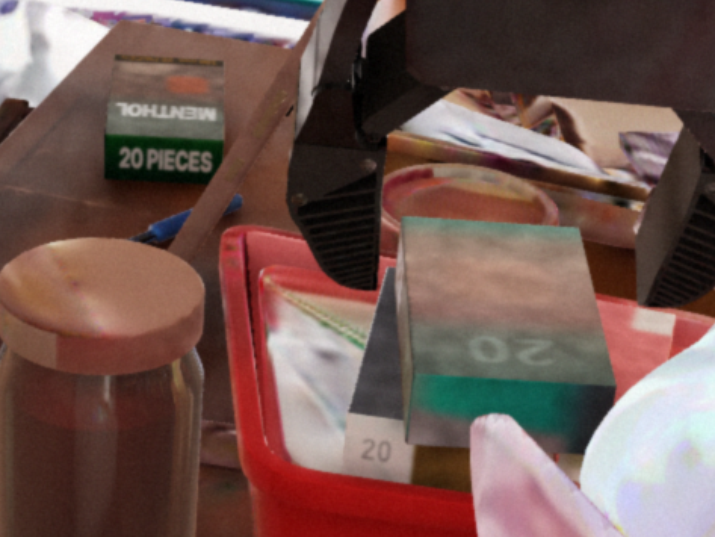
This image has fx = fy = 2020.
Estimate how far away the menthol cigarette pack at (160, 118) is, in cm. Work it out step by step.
True size ≈ 5.4 cm
Edge pixels: (106, 116), (223, 122)
Size in pixels = sqrt((223 - 106)^2 + (122 - 116)^2) = 117 px
Depth = focal length * true size / size in pixels = 2020 * 5.4 / 117 = 93.2 cm
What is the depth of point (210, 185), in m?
0.762
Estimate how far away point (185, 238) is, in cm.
77.5
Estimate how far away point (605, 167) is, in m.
0.777
